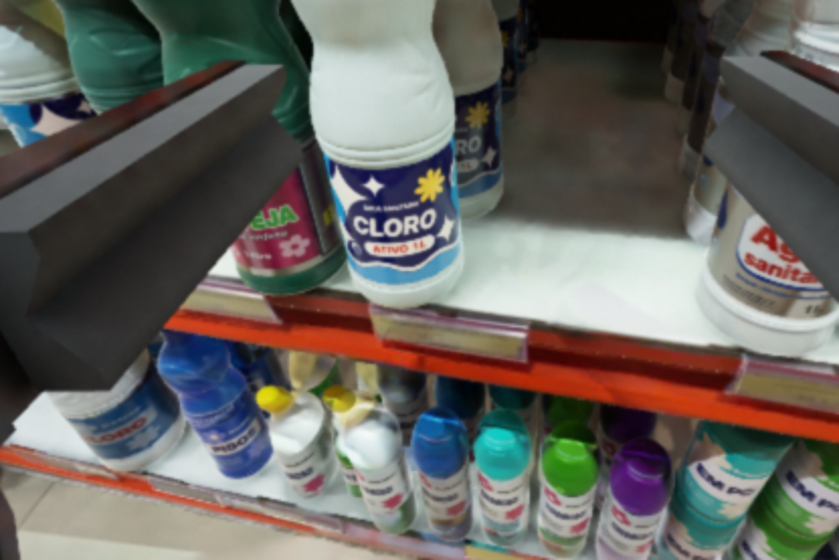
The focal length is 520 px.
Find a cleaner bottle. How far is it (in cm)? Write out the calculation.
Position in the image: (571, 538)
Edge pixels: (540, 514), (590, 521)
Apparent size = sqrt((590 - 540)**2 + (521 - 514)**2) = 50 px
True size ~ 4.9 cm
Distance from the camera = focal length * true size / apparent size = 520 * 4.9 / 50 = 51.0 cm
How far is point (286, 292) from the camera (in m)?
0.342
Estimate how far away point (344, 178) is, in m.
0.283
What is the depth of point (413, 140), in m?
0.267
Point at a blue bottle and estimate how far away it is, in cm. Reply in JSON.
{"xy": [223, 407], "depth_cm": 58.1}
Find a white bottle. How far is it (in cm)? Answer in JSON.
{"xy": [298, 427], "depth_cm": 56.1}
